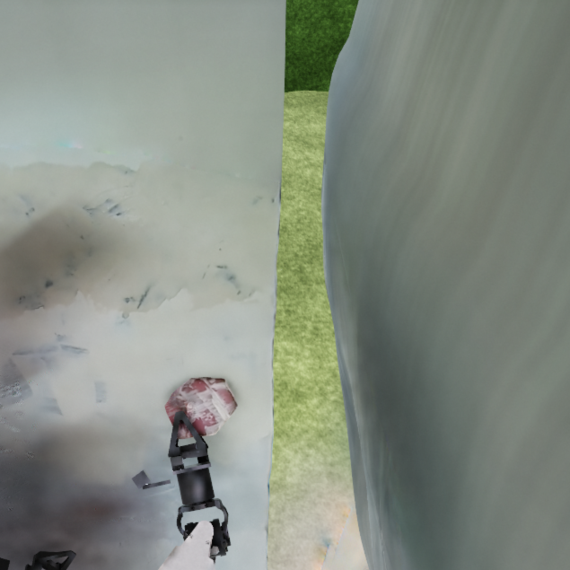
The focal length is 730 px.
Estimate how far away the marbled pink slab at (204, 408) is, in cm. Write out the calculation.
Physical size ≈ 10.2 cm
Edge pixels: (181, 385), (222, 426)
Apparent size = √((222 - 181)² + (426 - 385)²) = 58 px
Depth = focal length · physical size / apparent size = 730 · 10.2 / 58 = 128.4 cm
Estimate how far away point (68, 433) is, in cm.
136.1
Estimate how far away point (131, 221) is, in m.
1.15
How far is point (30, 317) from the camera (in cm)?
123.7
